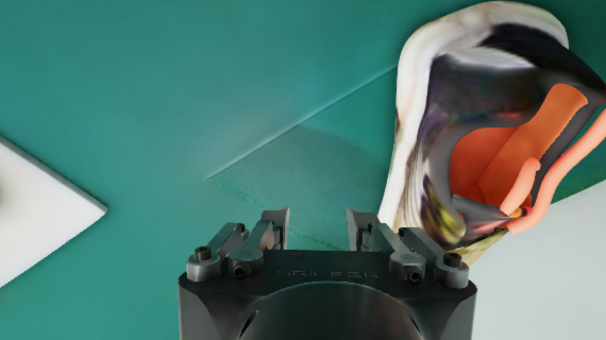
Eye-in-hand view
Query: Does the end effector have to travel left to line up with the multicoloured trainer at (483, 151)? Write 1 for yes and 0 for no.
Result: 0
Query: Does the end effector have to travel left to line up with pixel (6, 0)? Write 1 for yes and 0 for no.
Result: 1
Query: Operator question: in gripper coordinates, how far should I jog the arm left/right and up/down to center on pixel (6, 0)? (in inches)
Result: 7.6 inches to the left, 5.1 inches up.
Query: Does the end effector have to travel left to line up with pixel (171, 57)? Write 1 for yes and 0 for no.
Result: 1
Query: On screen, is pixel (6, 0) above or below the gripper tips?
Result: Above.
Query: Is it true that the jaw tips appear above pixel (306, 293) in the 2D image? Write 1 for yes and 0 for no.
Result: 1.
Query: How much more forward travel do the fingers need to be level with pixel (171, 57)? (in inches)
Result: 2.1 inches.
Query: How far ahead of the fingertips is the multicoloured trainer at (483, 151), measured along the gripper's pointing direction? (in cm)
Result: 8.3 centimetres.
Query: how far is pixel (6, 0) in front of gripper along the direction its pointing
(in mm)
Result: 25 millimetres.
